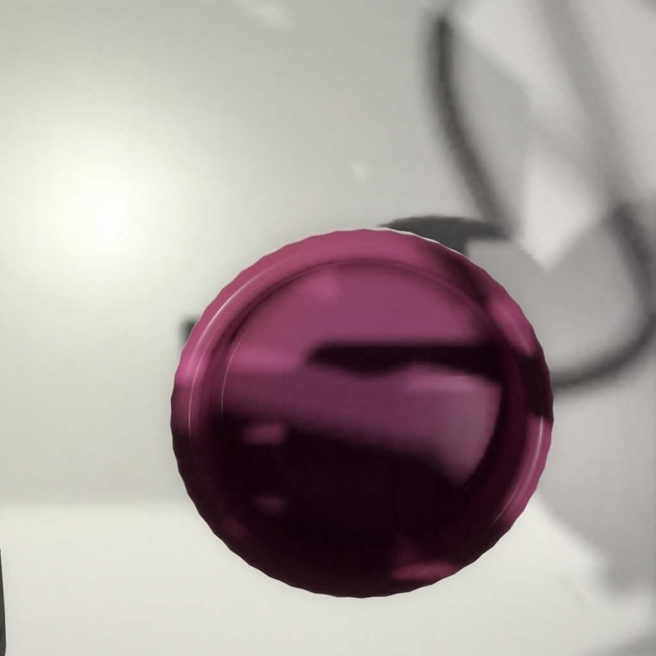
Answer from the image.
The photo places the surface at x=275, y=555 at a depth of 10 cm.
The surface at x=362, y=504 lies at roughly 11 cm from the camera.
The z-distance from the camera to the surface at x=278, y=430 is 11 cm.
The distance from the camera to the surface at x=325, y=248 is 9 cm.
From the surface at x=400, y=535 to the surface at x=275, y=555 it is 2 cm.
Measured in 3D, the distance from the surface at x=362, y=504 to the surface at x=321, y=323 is 3 cm.
